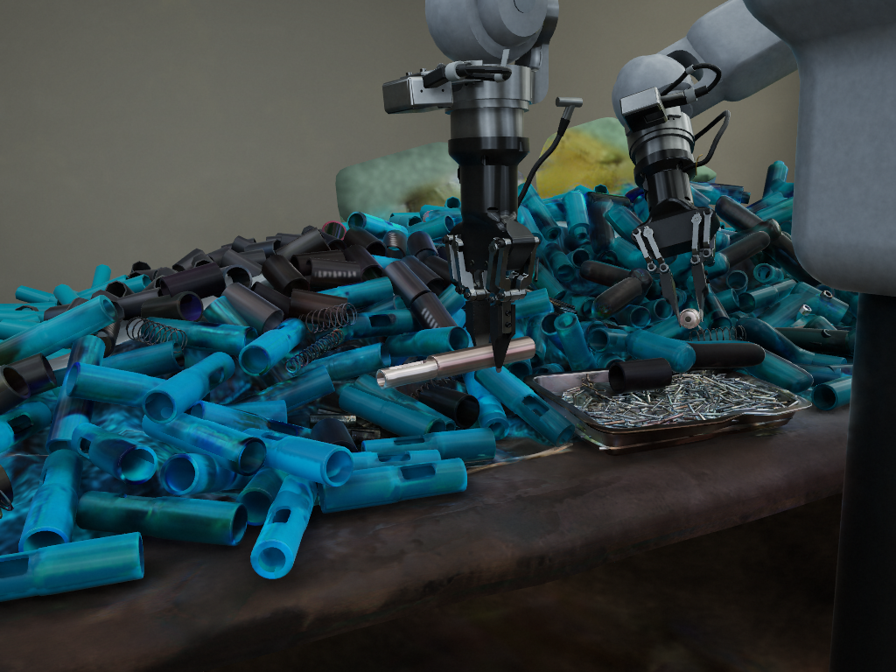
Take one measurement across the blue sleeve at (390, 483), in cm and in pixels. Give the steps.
Physical size ≈ 11.9 cm
Edges: (318, 495), (466, 472)
Apparent size = √((466 − 318)² + (495 − 472)²) = 150 px
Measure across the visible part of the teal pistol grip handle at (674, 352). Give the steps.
Physical size ≈ 15.5 cm
Edges: (626, 347), (761, 363)
Apparent size = √((761 − 626)² + (363 − 347)²) = 136 px
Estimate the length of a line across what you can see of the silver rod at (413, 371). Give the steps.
Physical size ≈ 5.3 cm
Edges: (376, 380), (437, 367)
Apparent size = √((437 − 376)² + (380 − 367)²) = 62 px
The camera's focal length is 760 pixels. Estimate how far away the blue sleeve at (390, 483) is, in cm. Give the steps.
Distance = focal length × physical size / apparent size = 760 × 11.9 / 150 = 60.3 cm
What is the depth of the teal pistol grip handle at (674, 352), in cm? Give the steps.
Distance = focal length × physical size / apparent size = 760 × 15.5 / 136 = 86.6 cm
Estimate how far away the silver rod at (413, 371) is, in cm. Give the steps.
Distance = focal length × physical size / apparent size = 760 × 5.3 / 62 = 65.0 cm
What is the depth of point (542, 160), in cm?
68.1
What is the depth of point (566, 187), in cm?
221.5
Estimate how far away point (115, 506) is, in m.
0.534
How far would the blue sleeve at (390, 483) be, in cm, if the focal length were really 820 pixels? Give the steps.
Distance = focal length × physical size / apparent size = 820 × 11.9 / 150 = 65.1 cm
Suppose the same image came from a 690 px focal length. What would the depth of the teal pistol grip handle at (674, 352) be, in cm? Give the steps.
Distance = focal length × physical size / apparent size = 690 × 15.5 / 136 = 78.6 cm
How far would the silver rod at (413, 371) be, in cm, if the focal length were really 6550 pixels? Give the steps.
Distance = focal length × physical size / apparent size = 6550 × 5.3 / 62 = 559.9 cm
